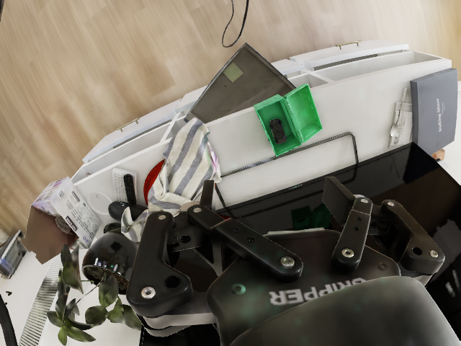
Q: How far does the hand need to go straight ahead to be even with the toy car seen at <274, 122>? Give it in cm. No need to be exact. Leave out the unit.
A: 40
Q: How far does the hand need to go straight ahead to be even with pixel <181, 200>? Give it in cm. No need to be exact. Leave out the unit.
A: 33
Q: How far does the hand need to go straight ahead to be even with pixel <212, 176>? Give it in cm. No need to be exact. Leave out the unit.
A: 38
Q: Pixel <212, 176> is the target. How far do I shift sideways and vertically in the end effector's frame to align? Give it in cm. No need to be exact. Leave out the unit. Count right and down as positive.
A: -7, 17
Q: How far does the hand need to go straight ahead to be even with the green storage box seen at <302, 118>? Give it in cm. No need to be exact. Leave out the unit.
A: 41
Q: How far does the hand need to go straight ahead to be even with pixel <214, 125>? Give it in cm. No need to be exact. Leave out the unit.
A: 42
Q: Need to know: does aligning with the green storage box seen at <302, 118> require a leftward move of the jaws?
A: No
